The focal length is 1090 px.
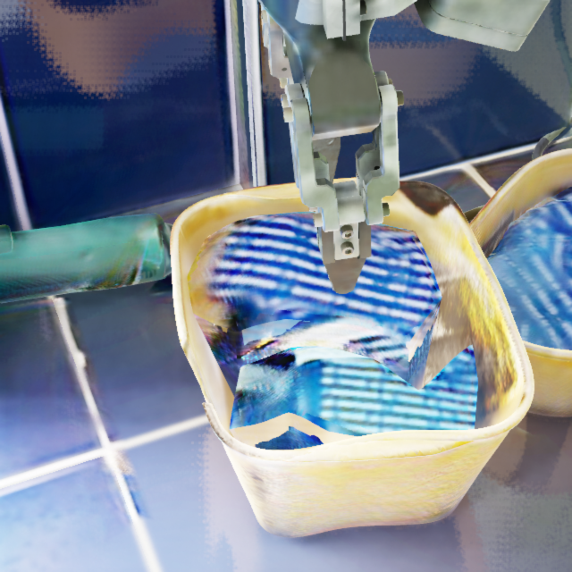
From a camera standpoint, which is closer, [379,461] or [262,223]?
[379,461]

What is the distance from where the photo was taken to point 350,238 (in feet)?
1.430

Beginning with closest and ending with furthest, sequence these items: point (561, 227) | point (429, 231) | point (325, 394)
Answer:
point (325, 394) < point (429, 231) < point (561, 227)

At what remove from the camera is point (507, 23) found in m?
0.391

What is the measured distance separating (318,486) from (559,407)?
169mm

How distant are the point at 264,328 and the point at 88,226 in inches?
5.62

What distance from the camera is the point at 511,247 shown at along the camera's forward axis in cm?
66.6

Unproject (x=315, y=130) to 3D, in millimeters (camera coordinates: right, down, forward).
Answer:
(10, -54, 380)

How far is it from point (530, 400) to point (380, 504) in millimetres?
91

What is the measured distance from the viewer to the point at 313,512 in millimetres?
519

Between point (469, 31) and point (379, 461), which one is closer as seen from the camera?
point (469, 31)

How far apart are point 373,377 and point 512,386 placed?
0.068 m

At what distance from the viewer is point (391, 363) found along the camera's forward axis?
0.561 meters

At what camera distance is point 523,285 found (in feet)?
2.103

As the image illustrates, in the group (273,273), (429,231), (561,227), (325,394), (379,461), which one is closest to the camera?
(379,461)

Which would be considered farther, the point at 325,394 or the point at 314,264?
the point at 314,264

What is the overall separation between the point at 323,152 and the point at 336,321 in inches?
3.94

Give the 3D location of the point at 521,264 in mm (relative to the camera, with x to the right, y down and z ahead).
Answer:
(141, -13, 654)

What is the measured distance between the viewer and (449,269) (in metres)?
0.597

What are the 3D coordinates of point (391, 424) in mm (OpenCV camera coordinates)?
(50, 66, 516)

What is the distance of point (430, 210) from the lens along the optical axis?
0.608m

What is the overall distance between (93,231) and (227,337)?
124 mm

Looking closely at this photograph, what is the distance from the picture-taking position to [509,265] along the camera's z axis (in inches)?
25.72
